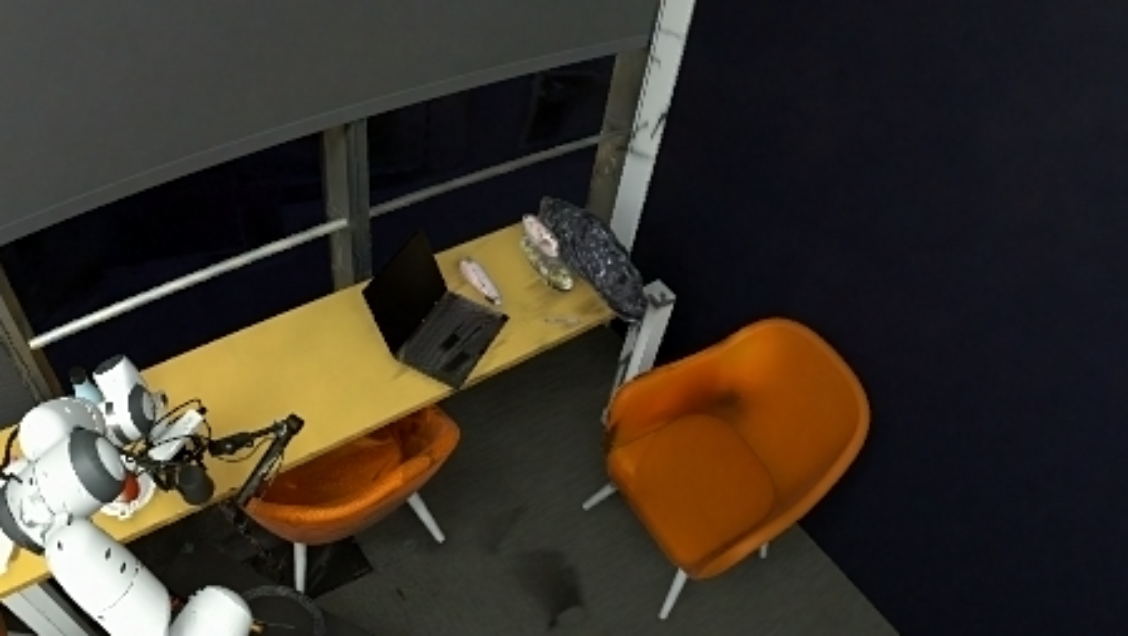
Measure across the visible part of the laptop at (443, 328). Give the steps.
Actual size: about 35.3 cm
Edges: (383, 266), (477, 363)
Apparent size = sqrt((477 - 383)^2 + (363 - 266)^2) = 135 px
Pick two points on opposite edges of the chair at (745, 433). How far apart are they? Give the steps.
Actual size: about 74.7 cm
Edges: (635, 511), (846, 364)
Apparent size = sqrt((846 - 635)^2 + (511 - 364)^2) = 257 px
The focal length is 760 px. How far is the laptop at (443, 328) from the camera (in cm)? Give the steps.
Distance = focal length * actual size / apparent size = 760 * 35.3 / 135 = 198.7 cm
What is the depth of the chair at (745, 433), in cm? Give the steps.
Distance = focal length * actual size / apparent size = 760 * 74.7 / 257 = 220.9 cm
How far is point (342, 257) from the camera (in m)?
2.244
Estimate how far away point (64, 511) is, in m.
0.890
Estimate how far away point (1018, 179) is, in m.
1.470
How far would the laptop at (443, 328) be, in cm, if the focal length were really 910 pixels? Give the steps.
Distance = focal length * actual size / apparent size = 910 * 35.3 / 135 = 237.9 cm
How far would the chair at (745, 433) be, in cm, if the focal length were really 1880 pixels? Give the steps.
Distance = focal length * actual size / apparent size = 1880 * 74.7 / 257 = 546.4 cm
